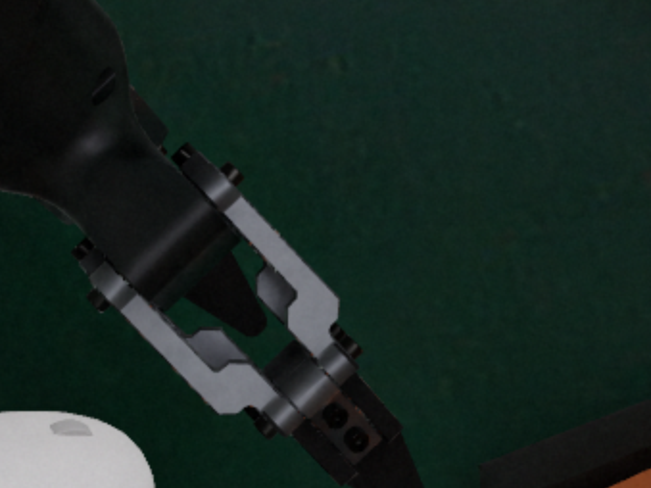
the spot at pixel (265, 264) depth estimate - 0.41 m
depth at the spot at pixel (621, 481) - 0.55 m
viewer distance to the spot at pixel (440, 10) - 0.86 m
